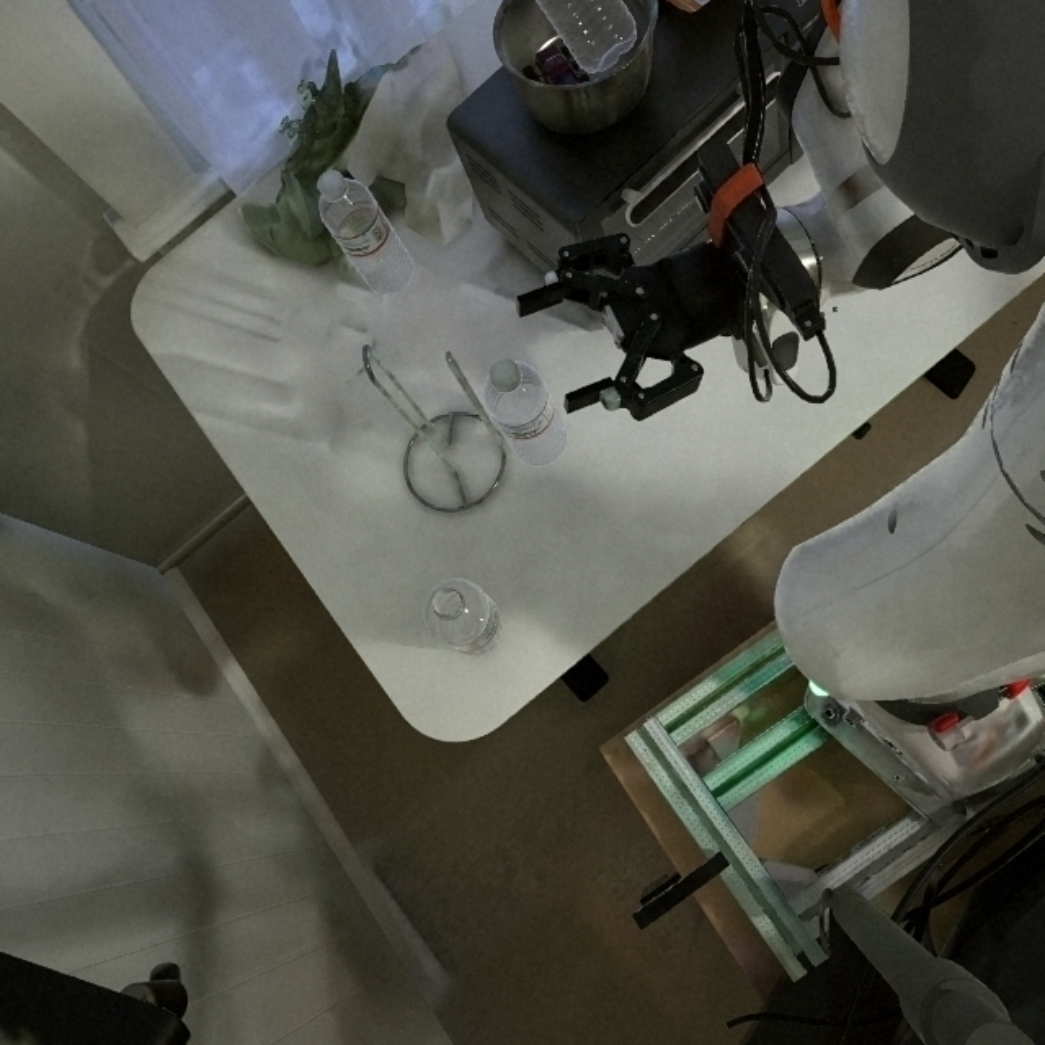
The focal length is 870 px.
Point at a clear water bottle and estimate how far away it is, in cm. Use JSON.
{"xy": [384, 270], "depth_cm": 104.7}
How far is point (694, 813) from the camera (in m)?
0.825
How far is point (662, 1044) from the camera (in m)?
1.462
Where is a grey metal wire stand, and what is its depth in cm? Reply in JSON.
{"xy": [490, 426], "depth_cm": 94.1}
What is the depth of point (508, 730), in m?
1.671
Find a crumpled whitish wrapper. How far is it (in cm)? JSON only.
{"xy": [440, 204], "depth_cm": 110.8}
